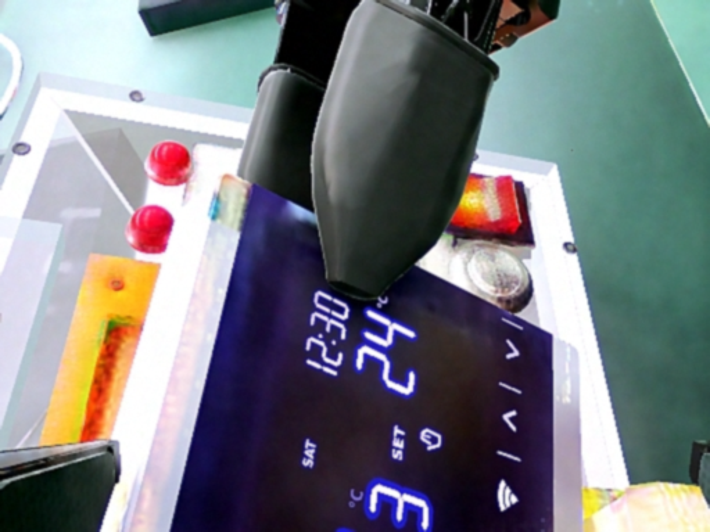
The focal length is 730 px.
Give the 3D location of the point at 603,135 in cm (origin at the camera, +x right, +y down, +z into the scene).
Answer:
(11.4, -6.0, 33.2)

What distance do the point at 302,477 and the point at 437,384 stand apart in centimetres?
3.2

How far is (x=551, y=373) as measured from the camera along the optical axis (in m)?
0.146

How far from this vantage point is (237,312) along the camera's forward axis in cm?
10.6

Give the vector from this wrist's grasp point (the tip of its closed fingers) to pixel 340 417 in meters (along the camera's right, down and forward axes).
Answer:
(-0.009, -0.002, 0.015)

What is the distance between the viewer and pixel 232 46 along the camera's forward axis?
1.406 feet

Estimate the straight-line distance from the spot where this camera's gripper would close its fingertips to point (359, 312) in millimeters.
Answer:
31

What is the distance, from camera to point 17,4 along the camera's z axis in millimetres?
508

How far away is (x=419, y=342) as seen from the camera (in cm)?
12.7

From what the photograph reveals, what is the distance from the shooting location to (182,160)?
0.640ft

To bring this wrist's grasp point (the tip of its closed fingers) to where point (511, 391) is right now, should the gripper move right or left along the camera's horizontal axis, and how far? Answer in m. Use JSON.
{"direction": "right", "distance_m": 0.023}

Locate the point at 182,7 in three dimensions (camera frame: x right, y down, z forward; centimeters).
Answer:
(-10.4, -15.5, 43.7)

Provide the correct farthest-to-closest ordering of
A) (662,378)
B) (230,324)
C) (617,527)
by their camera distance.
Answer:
(662,378) > (617,527) > (230,324)

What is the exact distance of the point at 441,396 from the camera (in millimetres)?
126

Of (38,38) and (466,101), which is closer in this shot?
(466,101)

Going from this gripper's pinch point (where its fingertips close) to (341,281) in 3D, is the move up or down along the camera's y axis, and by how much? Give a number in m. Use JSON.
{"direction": "up", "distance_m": 0.023}

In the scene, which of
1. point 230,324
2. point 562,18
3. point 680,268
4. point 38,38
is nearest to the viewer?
point 230,324

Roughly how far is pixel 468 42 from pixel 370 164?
26mm

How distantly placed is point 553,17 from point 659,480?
0.164m

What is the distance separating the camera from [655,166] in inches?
12.42

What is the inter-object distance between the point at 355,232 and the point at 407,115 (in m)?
0.020

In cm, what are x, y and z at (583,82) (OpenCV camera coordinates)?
(11.1, -8.9, 35.4)

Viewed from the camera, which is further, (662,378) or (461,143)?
(662,378)

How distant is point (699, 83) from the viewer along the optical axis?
1302mm

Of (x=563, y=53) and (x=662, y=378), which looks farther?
(x=563, y=53)
